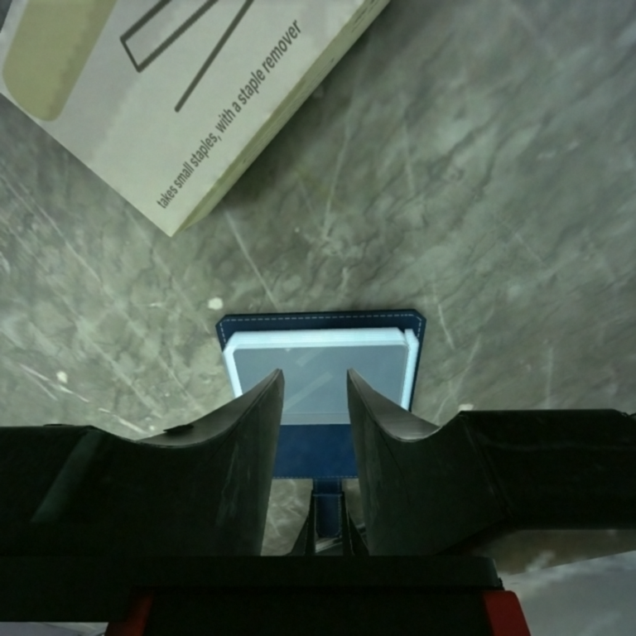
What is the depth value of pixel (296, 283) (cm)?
I'd estimate 13.9 cm.

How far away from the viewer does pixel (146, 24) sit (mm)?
Somewhere near 68 mm.

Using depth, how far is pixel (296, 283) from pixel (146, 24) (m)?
Around 0.093 m.

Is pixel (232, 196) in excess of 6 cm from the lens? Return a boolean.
true

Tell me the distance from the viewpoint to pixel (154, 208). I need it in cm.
Looks like 8.9 cm.

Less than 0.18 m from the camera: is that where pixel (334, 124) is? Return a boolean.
true

